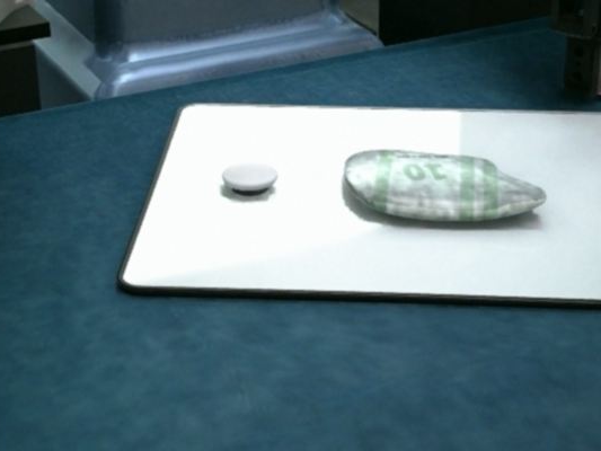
(1) Which is nearer to us in this shot, the white disc located at column 263, row 177 or the spot at column 377, row 102? Use a full sentence.
Solution: Of the spot at column 377, row 102 and the white disc located at column 263, row 177, the one nearer the lens is the white disc located at column 263, row 177.
(2) distance camera the spot at column 351, row 42
Use a full sentence.
Solution: The spot at column 351, row 42 lies at roughly 44.1 in from the camera.
(3) Along the viewing direction, how far away is the spot at column 361, row 238? Use a full sentence.
Solution: The camera is separated from the spot at column 361, row 238 by 27.5 in.
(4) How far off is the spot at column 547, row 2 from whoever took this picture? Use a full sentence.
Solution: Measured from the camera, the spot at column 547, row 2 is 46.2 in away.
(5) The white disc located at column 263, row 177 to the spot at column 72, row 282, how far? Use a full sentence.
Solution: The vector from the white disc located at column 263, row 177 to the spot at column 72, row 282 has a length of 4.8 in.
(6) 20 in — is the spot at column 33, row 27 closer than that to the camera?
Solution: No.
